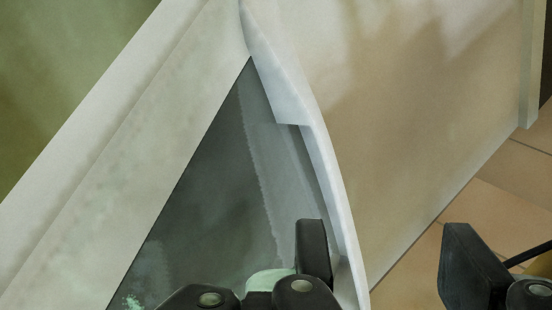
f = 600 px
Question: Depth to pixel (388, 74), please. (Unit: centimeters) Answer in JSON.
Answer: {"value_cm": 118.8}

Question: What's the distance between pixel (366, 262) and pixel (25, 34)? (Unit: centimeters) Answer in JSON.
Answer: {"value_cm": 101.1}

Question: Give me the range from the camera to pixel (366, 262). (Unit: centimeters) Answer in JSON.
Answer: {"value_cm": 144.5}

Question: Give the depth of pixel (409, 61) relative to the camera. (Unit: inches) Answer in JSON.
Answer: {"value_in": 48.1}

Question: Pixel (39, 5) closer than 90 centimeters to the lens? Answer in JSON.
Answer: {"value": true}

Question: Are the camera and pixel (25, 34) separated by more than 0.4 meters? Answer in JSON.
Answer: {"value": true}

